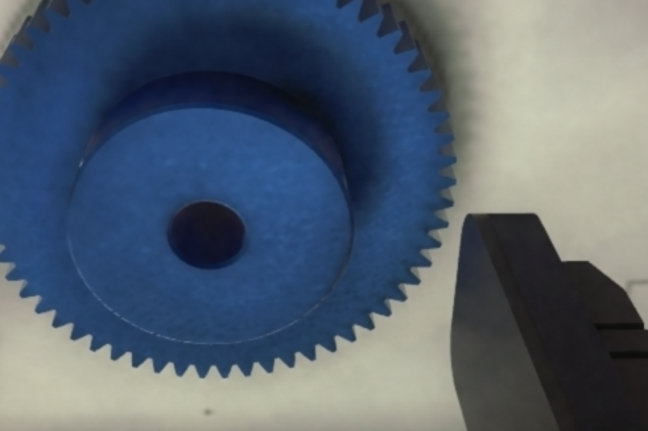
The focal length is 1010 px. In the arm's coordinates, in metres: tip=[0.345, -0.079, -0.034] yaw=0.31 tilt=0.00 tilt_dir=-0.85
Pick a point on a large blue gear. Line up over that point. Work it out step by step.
Large blue gear: pixel (207, 137)
Going straight down, the gripper lands at: (209, 156)
Error right in the picture ≈ 0.001 m
Error up in the picture ≈ 0.013 m
Picture right, in the arm's axes = (cos(yaw), sin(yaw)) = (cos(0.31), sin(0.31)) = (0.952, 0.305)
Picture up, in the arm's axes = (-sin(yaw), cos(yaw)) = (-0.305, 0.952)
Move = error right × picture right + error up × picture up = 0.001 × (0.952, 0.305) + 0.013 × (-0.305, 0.952) = (-0.003, 0.013) m
Target = tip + move = (0.345, -0.079) + (-0.003, 0.013) = (0.342, -0.066) m
Length of the move = √((-0.003)² + 0.013²) = 0.013 m
Lined up before moving (within 0.02 m)? 0.013 < 0.02, so yes
